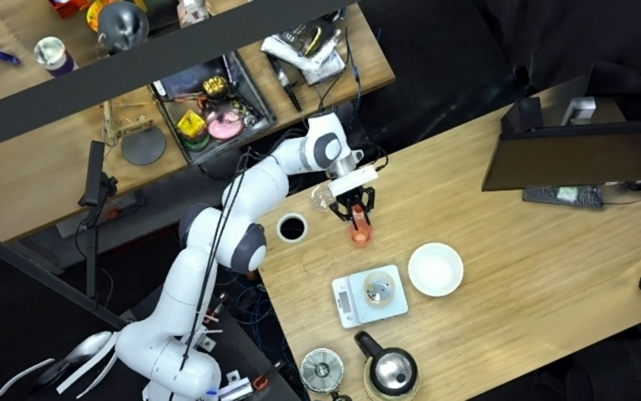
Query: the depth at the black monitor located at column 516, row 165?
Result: From the look of it, the black monitor located at column 516, row 165 is 204 centimeters from the camera.
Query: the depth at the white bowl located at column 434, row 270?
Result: From the look of it, the white bowl located at column 434, row 270 is 226 centimeters from the camera.
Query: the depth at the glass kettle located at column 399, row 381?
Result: From the look of it, the glass kettle located at column 399, row 381 is 195 centimeters from the camera.
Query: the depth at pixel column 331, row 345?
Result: From the look of it, pixel column 331, row 345 is 222 centimeters from the camera.
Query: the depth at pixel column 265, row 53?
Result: From the look of it, pixel column 265, row 53 is 258 centimeters from the camera.
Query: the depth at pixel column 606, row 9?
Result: From the look of it, pixel column 606, row 9 is 243 centimeters from the camera.
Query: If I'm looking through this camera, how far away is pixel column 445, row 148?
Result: The picture puts pixel column 445, row 148 at a depth of 239 centimeters.
